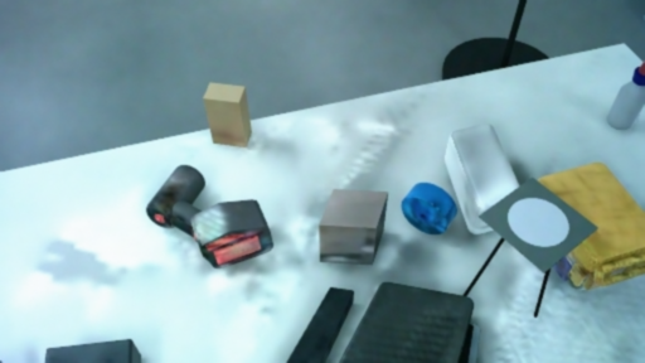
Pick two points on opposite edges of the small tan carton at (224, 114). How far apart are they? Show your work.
True size ≈ 7.1 cm
Edge pixels: (207, 117), (249, 111)
Size in the image = √((249 - 207)² + (117 - 111)²) = 42 px
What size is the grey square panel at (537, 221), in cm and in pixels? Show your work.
True size ≈ 11.1 cm
Edge pixels: (506, 195), (571, 250)
Size in the image = √((571 - 506)² + (250 - 195)²) = 85 px
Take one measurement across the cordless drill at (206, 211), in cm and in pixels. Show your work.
True size ≈ 19.3 cm
Edge pixels: (165, 181), (262, 254)
Size in the image = √((262 - 165)² + (254 - 181)²) = 121 px
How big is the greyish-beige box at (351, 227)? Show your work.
True size ≈ 11.4 cm
Edge pixels: (350, 263), (354, 190)
Size in the image = √((354 - 350)² + (263 - 190)²) = 73 px
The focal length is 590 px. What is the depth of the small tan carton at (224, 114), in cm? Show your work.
Depth = focal length × true size / size in the image = 590 × 7.1 / 42 = 99.7 cm
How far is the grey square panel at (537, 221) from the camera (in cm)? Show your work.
Depth = focal length × true size / size in the image = 590 × 11.1 / 85 = 77.0 cm
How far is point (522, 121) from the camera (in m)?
1.09
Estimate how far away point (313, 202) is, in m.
0.97
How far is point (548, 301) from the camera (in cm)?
85.6
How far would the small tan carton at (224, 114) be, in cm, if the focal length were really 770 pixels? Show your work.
Depth = focal length × true size / size in the image = 770 × 7.1 / 42 = 130.2 cm
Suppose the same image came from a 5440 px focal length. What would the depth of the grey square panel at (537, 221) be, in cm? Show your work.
Depth = focal length × true size / size in the image = 5440 × 11.1 / 85 = 710.4 cm
